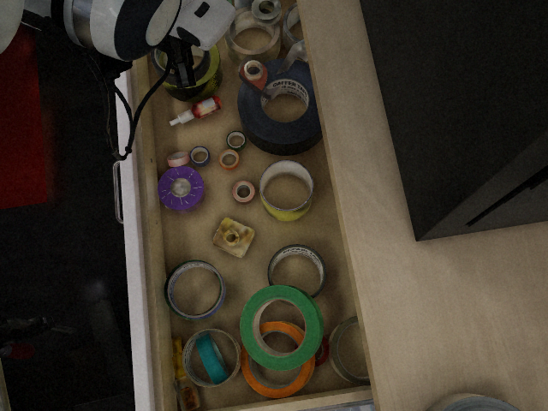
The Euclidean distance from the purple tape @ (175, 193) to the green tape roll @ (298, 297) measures 0.264m.
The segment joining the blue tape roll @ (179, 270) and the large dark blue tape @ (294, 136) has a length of 0.274m.
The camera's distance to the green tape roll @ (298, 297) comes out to 0.714m.
